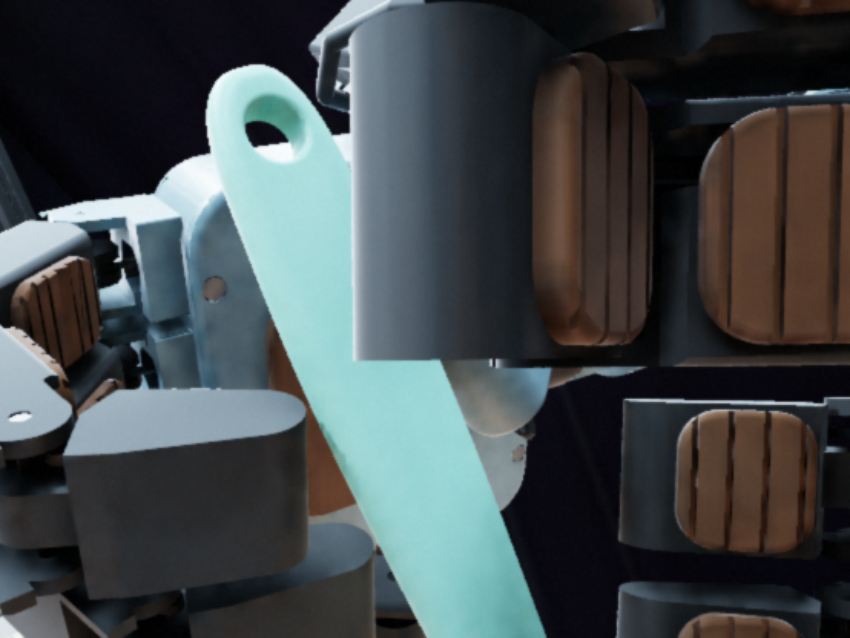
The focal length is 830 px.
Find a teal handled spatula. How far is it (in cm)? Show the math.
Position in the image: (451, 503)
Edge pixels: (368, 523), (483, 469)
Apparent size = sqrt((483 - 368)^2 + (523 - 469)^2) = 127 px
Real size: about 1.5 cm
Depth = focal length * real size / apparent size = 830 * 1.5 / 127 = 9.8 cm
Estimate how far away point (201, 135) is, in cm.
150.2
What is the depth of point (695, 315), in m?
0.07
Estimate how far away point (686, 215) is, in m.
0.07
